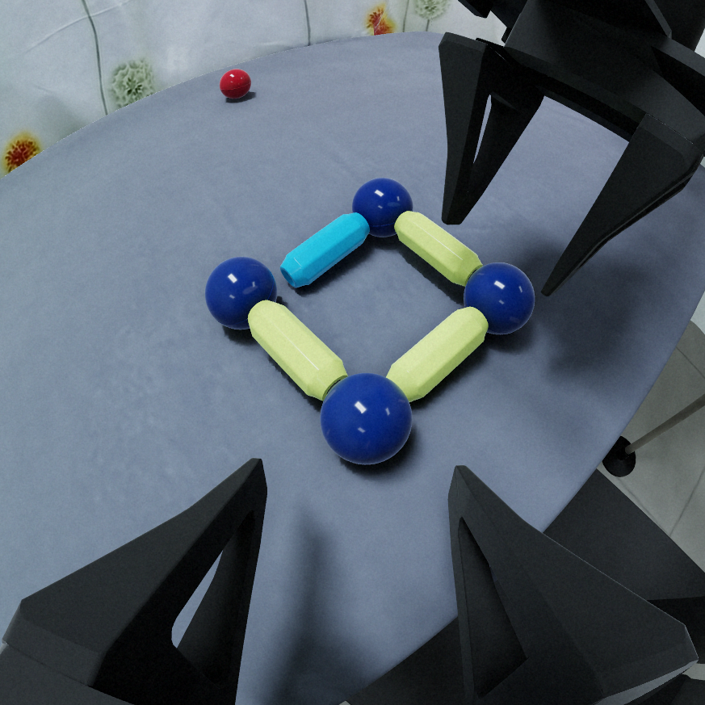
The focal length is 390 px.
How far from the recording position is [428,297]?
0.652 ft

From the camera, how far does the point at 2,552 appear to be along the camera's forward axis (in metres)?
0.123

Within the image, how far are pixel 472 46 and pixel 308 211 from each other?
15.4 centimetres

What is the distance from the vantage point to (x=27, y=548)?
126 millimetres

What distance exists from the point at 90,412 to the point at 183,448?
0.060m

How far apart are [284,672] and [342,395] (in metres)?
0.108

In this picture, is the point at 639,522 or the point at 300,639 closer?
the point at 300,639

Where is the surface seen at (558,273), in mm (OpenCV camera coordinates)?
(74, -29, 126)

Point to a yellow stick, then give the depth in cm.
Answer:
(445, 358), 15.7 cm

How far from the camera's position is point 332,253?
0.636ft

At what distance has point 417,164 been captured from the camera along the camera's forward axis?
0.268 metres

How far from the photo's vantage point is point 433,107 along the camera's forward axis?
1.088 ft

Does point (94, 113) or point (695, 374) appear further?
point (695, 374)

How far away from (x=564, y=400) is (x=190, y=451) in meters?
0.171

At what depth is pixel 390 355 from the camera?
180mm

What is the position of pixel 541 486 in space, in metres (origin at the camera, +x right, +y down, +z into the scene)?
(0.079, 0.056, 0.146)

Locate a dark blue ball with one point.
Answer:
(350,417)

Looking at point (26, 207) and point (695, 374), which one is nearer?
point (26, 207)

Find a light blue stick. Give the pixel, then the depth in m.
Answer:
(346, 235), 0.195 m

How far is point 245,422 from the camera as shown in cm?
16.3
